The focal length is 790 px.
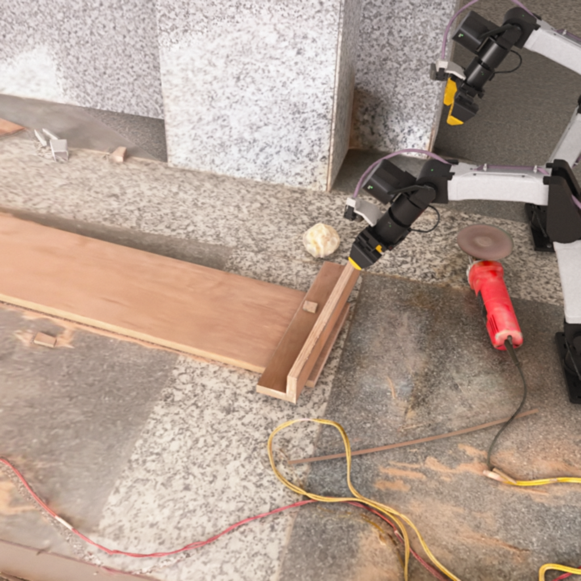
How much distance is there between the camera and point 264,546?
132.6cm

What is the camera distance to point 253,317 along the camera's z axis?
5.648 feet

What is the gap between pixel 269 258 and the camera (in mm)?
1915

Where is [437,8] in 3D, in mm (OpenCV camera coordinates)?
(374, -715, 2009)

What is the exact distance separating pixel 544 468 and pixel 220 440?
23.85 inches

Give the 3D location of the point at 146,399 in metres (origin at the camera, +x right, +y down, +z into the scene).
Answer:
(-0.284, 0.214, 1.563)

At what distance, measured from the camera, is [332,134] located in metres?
2.034

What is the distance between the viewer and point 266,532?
1.345 meters

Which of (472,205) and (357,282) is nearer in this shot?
(357,282)

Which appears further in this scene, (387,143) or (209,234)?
(387,143)

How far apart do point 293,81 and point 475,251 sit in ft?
2.020

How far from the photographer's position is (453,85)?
1.902 meters

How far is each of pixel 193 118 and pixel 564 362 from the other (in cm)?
112.0

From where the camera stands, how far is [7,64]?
2436mm

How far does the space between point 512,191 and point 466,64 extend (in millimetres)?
1504

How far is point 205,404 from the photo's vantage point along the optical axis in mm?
1558

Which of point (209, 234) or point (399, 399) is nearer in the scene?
point (399, 399)
